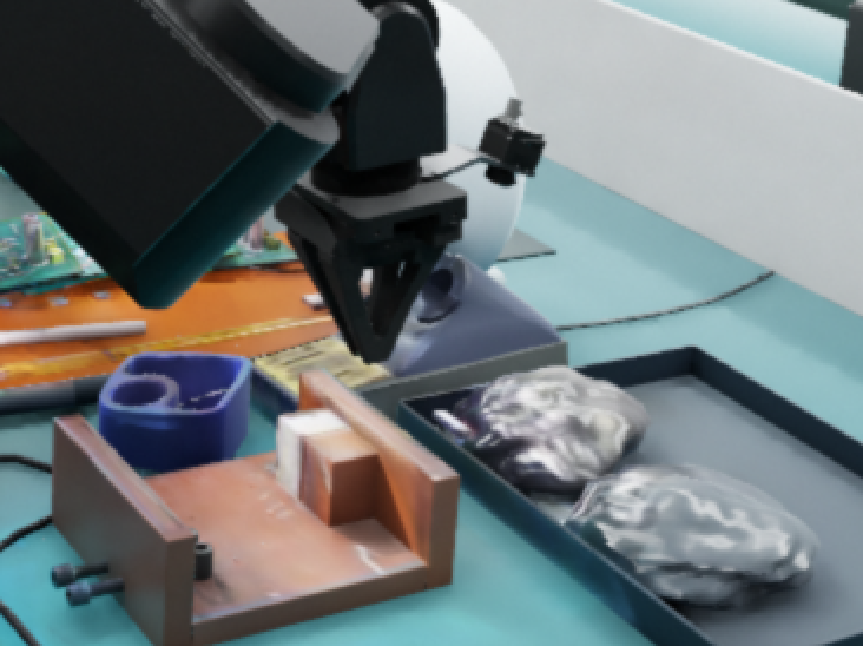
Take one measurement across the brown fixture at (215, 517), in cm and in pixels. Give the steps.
True size ~ 20.2 cm
Edge pixels: (70, 544), (457, 473)
Size in pixels = sqrt((457 - 70)**2 + (544 - 473)**2) = 393 px
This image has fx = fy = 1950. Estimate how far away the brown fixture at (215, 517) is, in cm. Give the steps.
Depth = focal length * true size / size in pixels = 1950 * 20.2 / 393 = 100.2 cm
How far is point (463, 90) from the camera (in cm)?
125.5
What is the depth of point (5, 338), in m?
1.229
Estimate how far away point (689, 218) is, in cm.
159.7
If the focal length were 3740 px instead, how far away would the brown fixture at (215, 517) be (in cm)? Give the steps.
Depth = focal length * true size / size in pixels = 3740 * 20.2 / 393 = 192.2 cm
